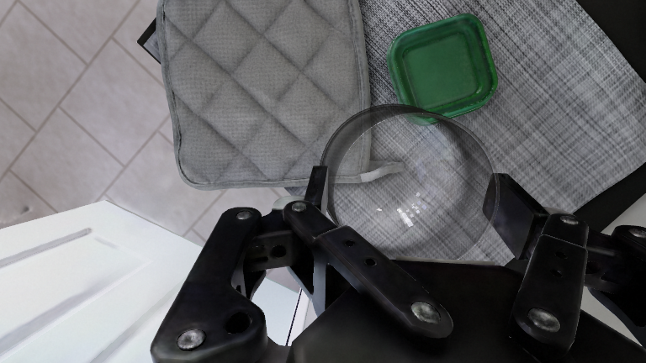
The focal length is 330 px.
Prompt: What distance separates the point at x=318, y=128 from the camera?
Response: 34.4 cm

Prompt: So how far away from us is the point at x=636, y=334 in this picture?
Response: 10.1 cm

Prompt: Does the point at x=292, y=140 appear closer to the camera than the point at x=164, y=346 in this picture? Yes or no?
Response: No

